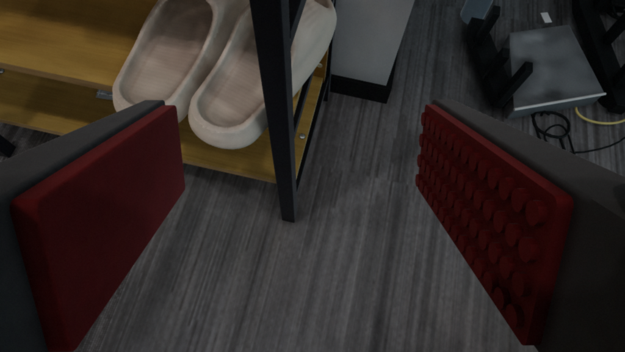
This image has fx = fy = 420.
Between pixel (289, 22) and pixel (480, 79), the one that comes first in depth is pixel (289, 22).
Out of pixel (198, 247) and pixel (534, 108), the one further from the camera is pixel (534, 108).
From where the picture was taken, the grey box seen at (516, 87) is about 860 mm away.
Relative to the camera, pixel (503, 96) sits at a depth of 875 mm.
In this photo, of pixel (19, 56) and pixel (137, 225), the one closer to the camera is pixel (137, 225).
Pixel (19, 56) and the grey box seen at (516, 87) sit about 853 mm from each other.
